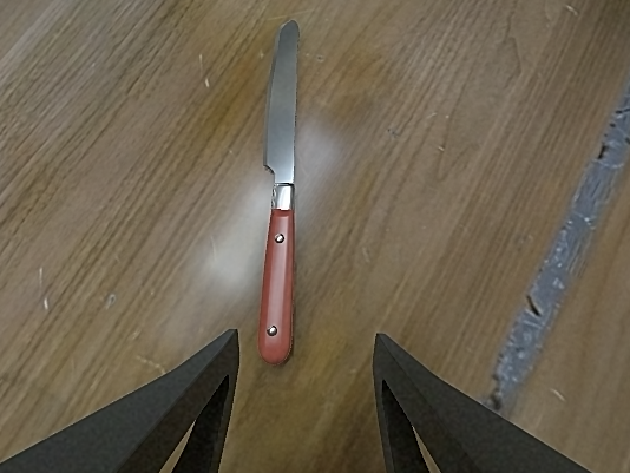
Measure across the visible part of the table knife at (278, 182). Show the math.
Real size ≈ 21.0 cm
Edges: (274, 364), (283, 23)
Size in pixels = √((283 − 274)² + (364 − 23)²) = 341 px
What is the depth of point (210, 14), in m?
0.23
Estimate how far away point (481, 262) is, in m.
0.21
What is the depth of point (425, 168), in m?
0.21
